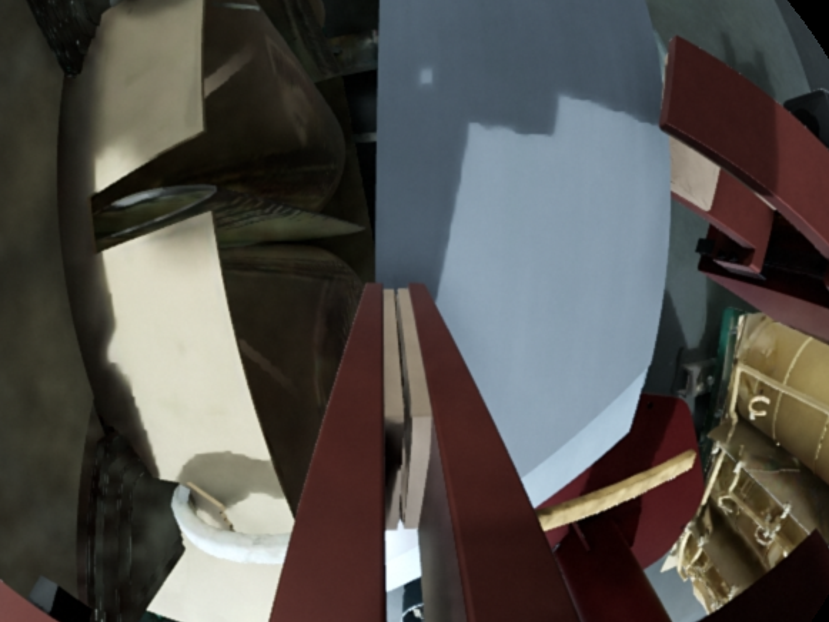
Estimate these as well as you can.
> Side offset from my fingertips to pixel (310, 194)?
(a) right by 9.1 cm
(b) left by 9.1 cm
(b) left by 9.1 cm
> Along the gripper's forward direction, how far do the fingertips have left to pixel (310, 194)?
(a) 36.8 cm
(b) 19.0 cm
(a) 36.8 cm
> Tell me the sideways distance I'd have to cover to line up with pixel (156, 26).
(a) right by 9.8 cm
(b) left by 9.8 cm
(b) left by 9.8 cm
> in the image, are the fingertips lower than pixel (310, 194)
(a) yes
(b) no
(a) yes
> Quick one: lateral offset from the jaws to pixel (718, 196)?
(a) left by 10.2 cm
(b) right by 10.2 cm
(b) right by 10.2 cm
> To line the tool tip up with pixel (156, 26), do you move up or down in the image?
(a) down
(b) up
(b) up
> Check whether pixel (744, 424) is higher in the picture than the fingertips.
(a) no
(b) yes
(a) no
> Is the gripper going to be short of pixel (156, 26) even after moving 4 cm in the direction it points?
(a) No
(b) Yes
(b) Yes
